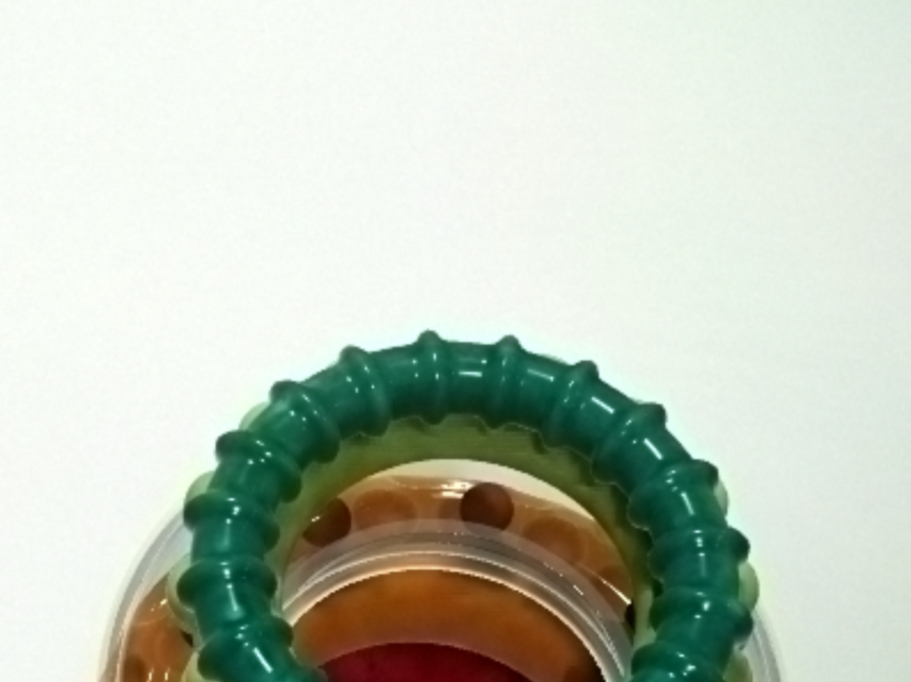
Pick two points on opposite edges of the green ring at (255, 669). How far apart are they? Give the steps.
True size ≈ 6.1 cm
Edge pixels: (190, 562), (747, 607)
Size in the image = √((747 - 190)² + (607 - 562)²) = 559 px
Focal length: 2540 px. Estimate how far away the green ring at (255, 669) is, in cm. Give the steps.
Depth = focal length · true size / size in the image = 2540 · 6.1 / 559 = 27.7 cm
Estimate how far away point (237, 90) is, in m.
0.486
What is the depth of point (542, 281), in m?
0.459
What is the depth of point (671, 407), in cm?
44.2
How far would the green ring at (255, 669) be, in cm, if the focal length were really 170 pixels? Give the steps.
Depth = focal length · true size / size in the image = 170 · 6.1 / 559 = 1.9 cm
